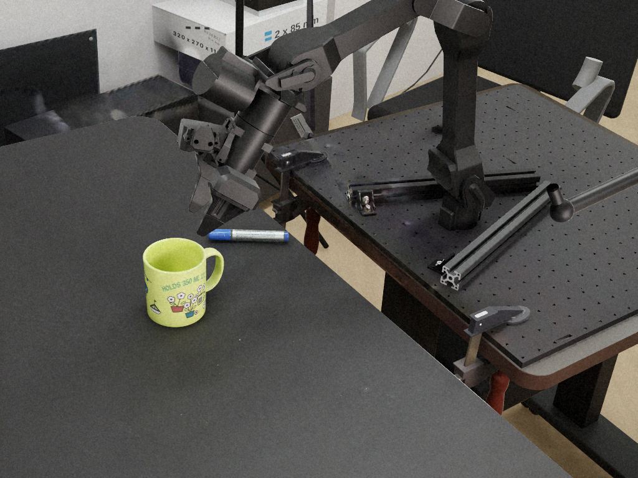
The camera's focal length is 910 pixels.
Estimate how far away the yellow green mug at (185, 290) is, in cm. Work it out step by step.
Actual size ≈ 12.3 cm
Endpoints: (181, 238), (188, 324)
Apparent size = √((188 - 181)² + (324 - 238)²) = 86 px
Distance = focal length · actual size / apparent size = 910 · 12.3 / 86 = 130.2 cm
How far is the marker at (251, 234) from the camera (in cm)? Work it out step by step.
Actual size ≈ 9.3 cm
Endpoints: (230, 234), (289, 236)
Apparent size = √((289 - 230)² + (236 - 234)²) = 59 px
Distance = focal length · actual size / apparent size = 910 · 9.3 / 59 = 143.4 cm
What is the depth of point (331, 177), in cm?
155.9
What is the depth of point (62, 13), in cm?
252.5
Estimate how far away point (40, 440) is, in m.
1.090
